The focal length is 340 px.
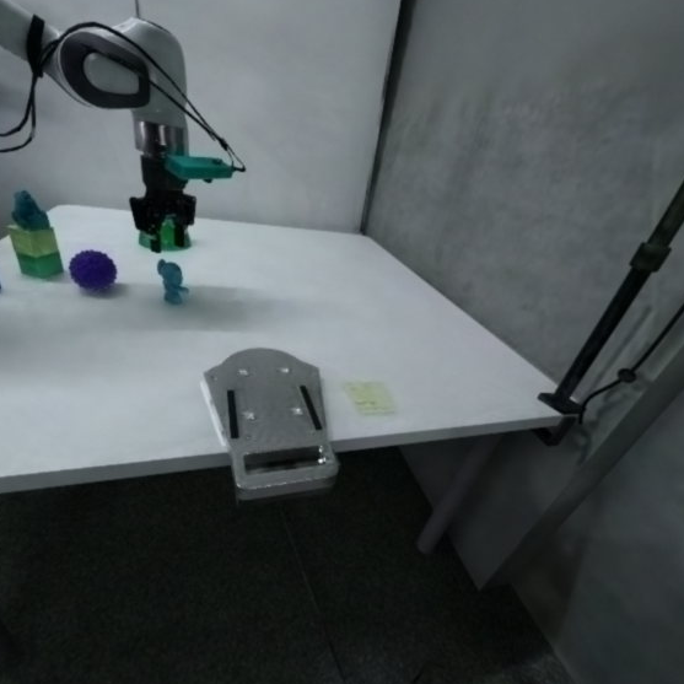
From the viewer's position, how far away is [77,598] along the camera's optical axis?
762 mm

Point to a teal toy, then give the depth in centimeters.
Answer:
(26, 217), 64.1 centimeters

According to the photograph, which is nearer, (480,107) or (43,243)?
(43,243)

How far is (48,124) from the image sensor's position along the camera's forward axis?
3.474 feet

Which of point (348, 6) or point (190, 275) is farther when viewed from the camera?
point (348, 6)

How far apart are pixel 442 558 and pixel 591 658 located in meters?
0.36

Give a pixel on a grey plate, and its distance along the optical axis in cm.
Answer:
(243, 399), 49.2 cm

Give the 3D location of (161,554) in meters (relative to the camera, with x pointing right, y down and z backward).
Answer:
(-0.477, 0.556, -0.875)

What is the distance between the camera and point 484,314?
94.6 centimetres

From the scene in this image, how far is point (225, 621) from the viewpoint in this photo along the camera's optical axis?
0.79m

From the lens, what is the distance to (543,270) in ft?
2.57

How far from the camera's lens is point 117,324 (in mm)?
621

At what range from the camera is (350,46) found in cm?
121.1

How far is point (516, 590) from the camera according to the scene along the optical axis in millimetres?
994

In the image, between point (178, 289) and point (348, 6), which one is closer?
point (178, 289)

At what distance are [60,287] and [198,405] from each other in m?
0.48

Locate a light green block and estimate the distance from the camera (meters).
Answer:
(28,242), 0.657 meters

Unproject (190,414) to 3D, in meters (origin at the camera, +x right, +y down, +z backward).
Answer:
(-0.217, 0.103, -0.475)

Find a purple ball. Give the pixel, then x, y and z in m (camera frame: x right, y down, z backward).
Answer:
[92, 267], at (-0.510, -0.153, -0.663)

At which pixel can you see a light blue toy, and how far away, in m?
(173, 274), 0.693 m

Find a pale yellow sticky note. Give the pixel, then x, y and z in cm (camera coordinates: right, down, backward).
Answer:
(372, 400), at (4.9, 9.9, -57.9)

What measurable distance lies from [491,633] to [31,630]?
1069mm

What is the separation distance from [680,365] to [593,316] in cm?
14.7
